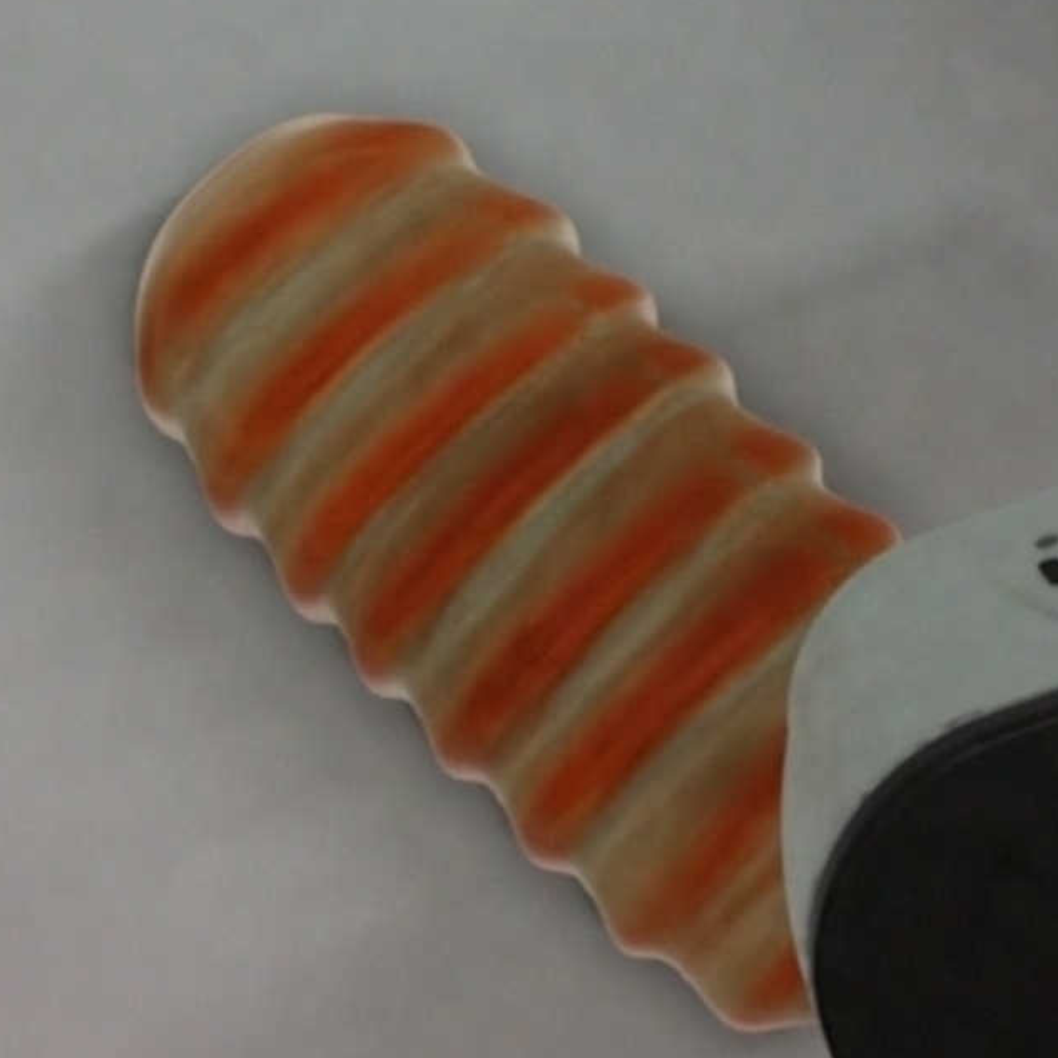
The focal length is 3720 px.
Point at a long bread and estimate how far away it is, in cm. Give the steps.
Location: (518, 610)
Edge pixels: (410, 701), (731, 374)
Size in pixels = √((731 - 410)² + (701 - 374)²) = 458 px
Actual size ≈ 6.1 cm
Distance from the camera = focal length · actual size / size in pixels = 3720 · 6.1 / 458 = 49.5 cm
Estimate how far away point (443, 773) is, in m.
0.517
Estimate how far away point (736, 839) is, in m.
0.467
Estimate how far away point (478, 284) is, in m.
0.491
